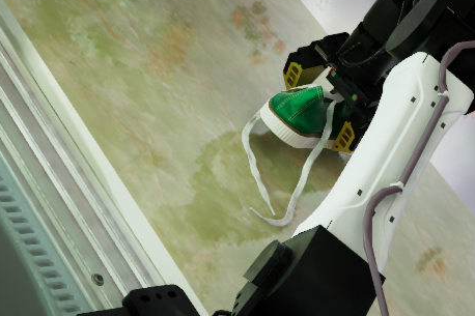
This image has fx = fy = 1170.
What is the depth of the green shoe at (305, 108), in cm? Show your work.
Real span ~ 7.1 cm
Endpoints: (277, 137), (323, 92)
Span in the image = sqrt((323 - 277)**2 + (137 - 92)**2) = 64 px
Depth = focal length * real span / span in the image = 1170 * 7.1 / 64 = 129.8 cm
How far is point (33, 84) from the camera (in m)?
1.137
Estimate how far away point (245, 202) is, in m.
1.211
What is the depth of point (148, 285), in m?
0.994
